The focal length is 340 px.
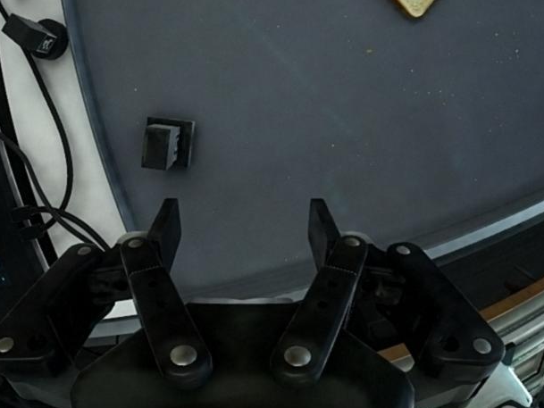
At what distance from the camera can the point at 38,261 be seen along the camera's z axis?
1.000 ft

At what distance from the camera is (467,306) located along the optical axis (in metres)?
0.086

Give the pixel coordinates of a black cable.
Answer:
(28, 164)

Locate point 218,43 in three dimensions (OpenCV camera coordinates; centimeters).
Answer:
(-4.7, -14.6, 28.1)

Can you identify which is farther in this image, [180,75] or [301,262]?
[301,262]

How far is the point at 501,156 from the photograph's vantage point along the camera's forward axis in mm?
340

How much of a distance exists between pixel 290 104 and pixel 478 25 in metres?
0.241

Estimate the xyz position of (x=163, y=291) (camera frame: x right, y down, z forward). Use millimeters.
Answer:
(-29, 24, 87)

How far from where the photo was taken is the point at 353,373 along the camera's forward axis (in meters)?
0.072

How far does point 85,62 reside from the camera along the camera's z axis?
10.64 inches

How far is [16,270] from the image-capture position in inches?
11.55

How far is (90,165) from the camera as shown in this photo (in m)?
0.303

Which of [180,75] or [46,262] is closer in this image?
[180,75]

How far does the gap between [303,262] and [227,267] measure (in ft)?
0.258

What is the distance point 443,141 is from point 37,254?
46.1cm

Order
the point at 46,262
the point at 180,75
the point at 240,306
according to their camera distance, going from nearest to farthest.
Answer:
the point at 240,306, the point at 180,75, the point at 46,262

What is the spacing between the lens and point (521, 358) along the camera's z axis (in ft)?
1.364

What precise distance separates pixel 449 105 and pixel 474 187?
3.96 inches
